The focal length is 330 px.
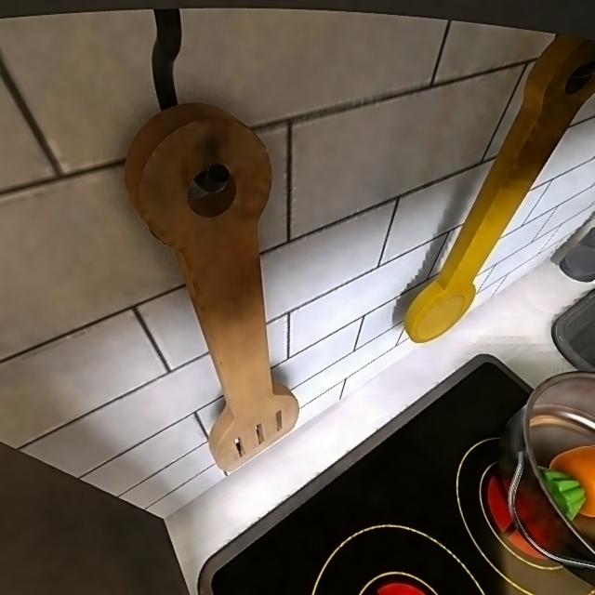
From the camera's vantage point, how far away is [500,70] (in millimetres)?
111

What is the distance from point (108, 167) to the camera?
65 mm

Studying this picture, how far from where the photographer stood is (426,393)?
271 mm

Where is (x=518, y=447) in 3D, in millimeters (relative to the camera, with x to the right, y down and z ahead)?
(138, 94, 208)

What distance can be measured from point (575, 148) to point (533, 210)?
44 mm

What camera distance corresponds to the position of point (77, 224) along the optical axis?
0.224ft

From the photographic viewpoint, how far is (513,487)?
0.189m

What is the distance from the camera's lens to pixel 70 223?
0.067m

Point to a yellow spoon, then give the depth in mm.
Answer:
(553,86), 94 mm

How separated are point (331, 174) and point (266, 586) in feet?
0.737

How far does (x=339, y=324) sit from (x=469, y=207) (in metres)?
0.088

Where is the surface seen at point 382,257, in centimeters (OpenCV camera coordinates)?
(3.8, -1.8, 15.1)

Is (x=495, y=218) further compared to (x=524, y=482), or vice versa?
(x=524, y=482)

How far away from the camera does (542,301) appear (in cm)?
34.0

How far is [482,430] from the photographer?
0.824 feet

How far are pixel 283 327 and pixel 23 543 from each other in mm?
99

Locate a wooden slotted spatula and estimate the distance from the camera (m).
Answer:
[178, 134], 0.045 m

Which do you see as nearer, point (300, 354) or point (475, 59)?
point (475, 59)

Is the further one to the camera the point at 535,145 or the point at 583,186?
the point at 583,186
